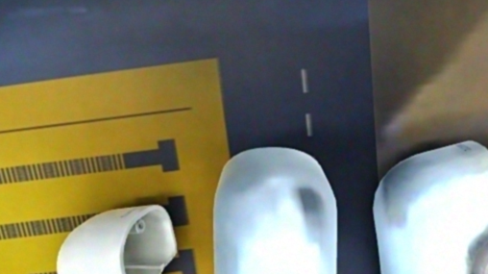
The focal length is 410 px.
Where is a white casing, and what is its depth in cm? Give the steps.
Location: (256, 263)
Opposite edges: (214, 258), (335, 258)
Apparent size = 335 − 214 = 121 px
Real size ≈ 2.7 cm
Depth = focal length × real size ÷ apparent size = 410 × 2.7 ÷ 121 = 9.1 cm
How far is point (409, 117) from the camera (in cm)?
14.7
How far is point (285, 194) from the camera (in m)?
0.087
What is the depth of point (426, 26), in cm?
14.0
